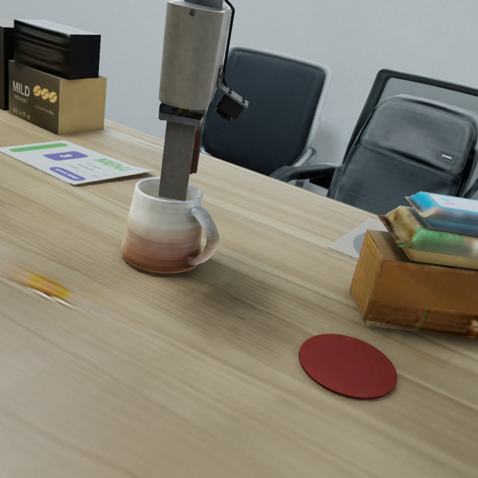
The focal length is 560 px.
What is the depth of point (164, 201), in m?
0.58
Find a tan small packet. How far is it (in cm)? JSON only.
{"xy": [465, 244], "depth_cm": 54.9}
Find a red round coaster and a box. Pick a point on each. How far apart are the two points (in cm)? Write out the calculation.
Red round coaster: pixel (345, 375), depth ≈ 49.6 cm
Box: pixel (76, 48), depth ≈ 94.0 cm
Difference across the image ≈ 58.2 cm
Depth difference = 94.0 - 49.6 = 44.4 cm
Straight-line distance = √(difference across the image² + depth difference²) = √(58.2² + 44.4²) = 73.2 cm
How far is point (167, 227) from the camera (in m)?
0.59
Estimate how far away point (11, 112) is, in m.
1.05
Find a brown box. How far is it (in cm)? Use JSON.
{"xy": [453, 310], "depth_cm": 58.4}
